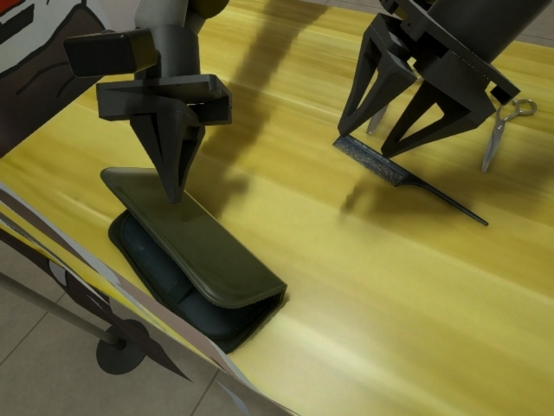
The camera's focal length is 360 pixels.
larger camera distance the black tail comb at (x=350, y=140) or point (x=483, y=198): black tail comb at (x=350, y=140)
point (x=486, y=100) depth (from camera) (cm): 25.4
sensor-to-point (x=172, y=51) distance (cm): 29.2
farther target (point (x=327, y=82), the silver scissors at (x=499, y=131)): point (x=327, y=82)
